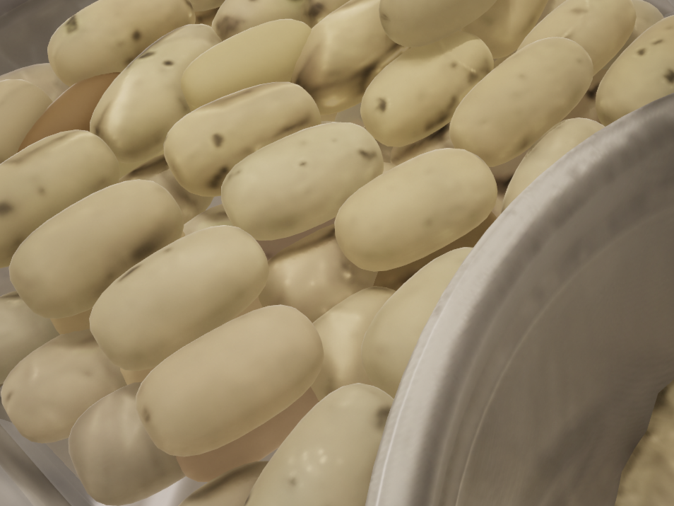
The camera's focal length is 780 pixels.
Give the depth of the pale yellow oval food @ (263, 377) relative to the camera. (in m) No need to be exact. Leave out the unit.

0.21

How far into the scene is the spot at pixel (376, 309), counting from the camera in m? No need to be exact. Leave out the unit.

0.24

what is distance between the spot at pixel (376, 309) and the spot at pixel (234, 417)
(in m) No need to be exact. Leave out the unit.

0.06

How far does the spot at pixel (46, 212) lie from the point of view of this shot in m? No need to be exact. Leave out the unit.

0.24

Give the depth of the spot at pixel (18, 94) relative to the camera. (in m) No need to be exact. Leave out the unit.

0.27

